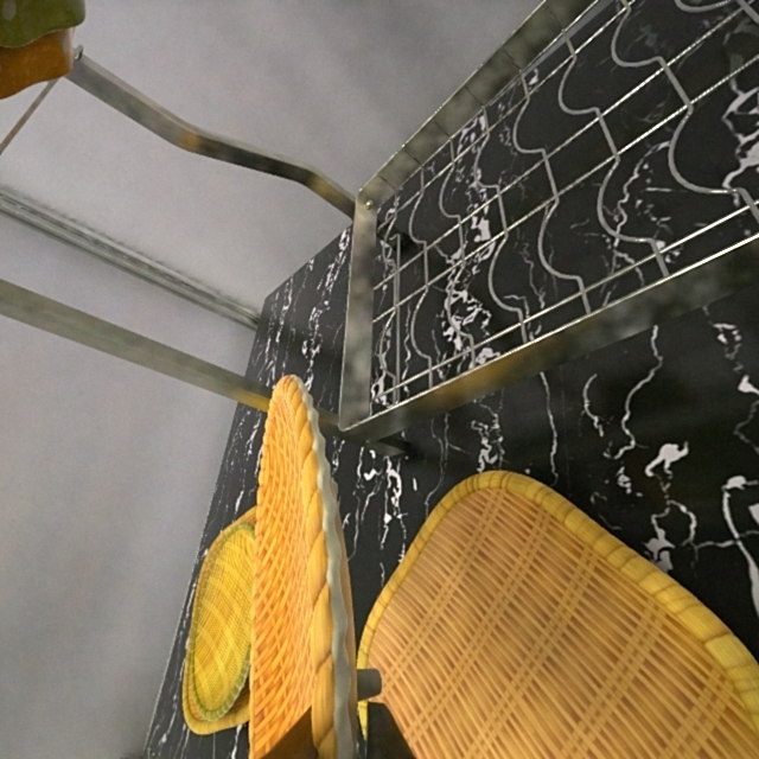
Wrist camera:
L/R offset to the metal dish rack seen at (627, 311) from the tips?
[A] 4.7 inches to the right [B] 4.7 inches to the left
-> A
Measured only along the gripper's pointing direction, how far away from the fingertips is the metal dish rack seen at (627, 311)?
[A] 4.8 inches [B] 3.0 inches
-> A
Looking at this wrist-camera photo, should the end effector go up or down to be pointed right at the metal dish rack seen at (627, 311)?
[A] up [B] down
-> A
